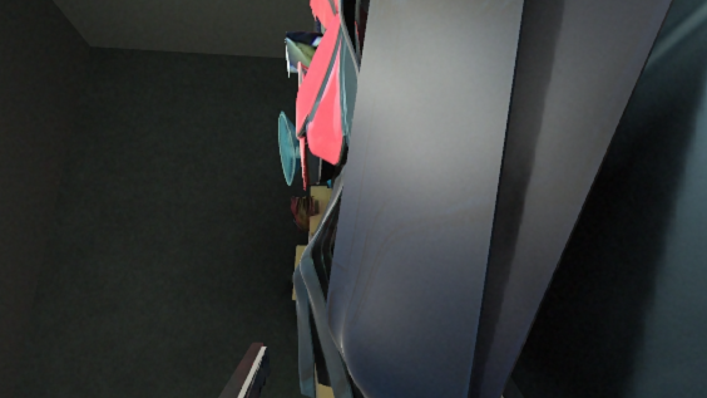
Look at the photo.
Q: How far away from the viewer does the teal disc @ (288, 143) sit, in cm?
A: 121.4 centimetres.
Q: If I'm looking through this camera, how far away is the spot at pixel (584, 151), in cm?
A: 6.6 centimetres.
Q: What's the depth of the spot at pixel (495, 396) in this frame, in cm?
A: 8.0 centimetres.
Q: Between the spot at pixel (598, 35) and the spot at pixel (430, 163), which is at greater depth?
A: The spot at pixel (430, 163).
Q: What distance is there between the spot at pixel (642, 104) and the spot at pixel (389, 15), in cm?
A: 8.9 centimetres.
